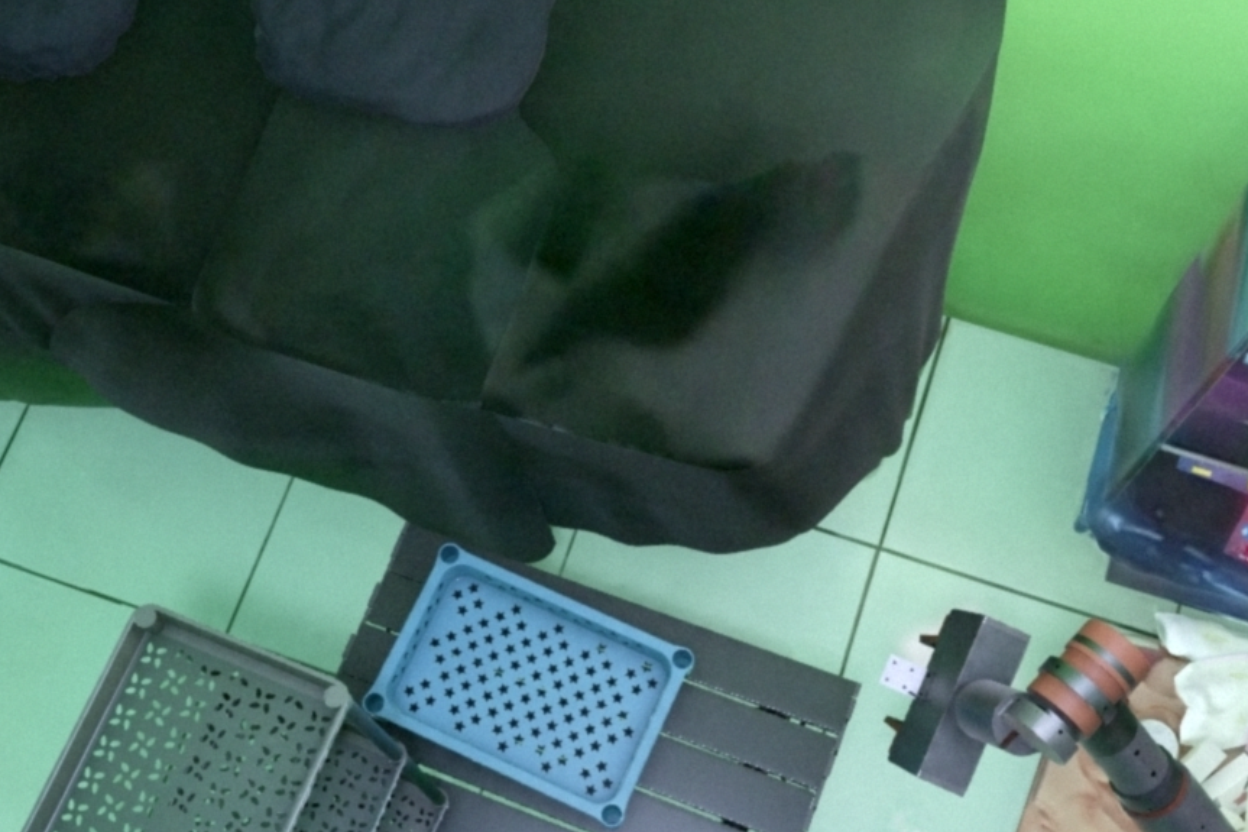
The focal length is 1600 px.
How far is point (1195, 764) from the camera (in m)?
1.997
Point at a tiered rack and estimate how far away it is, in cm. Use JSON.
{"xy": [327, 711], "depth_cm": 113.0}
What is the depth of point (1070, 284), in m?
2.071
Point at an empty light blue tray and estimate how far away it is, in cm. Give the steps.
Pixel: (663, 653)
Edges: (404, 623), (655, 741)
Span in the image = √((655 − 404)² + (741 − 623)²) = 277 px
True span ≈ 27.4 cm
Distance = focal length × true span / span in the image = 1600 × 27.4 / 277 = 158.3 cm
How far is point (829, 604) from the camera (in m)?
2.150
